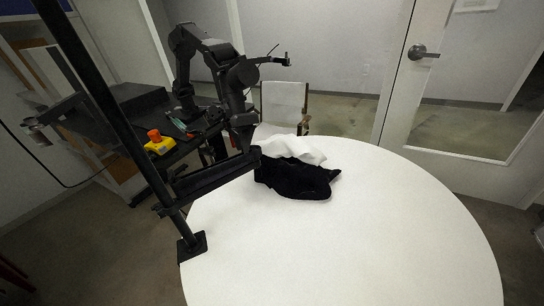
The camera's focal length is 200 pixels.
[INFO] farther item, the black stand at pixel column 102, row 90 vs the surface at column 185, row 149: The surface at column 185, row 149
[INFO] distance from camera to the white cloth at pixel column 295, row 143: 0.745 m
[INFO] distance the yellow emergency stop box at pixel column 165, row 144 to the black stand at pixel column 102, row 90: 0.436 m
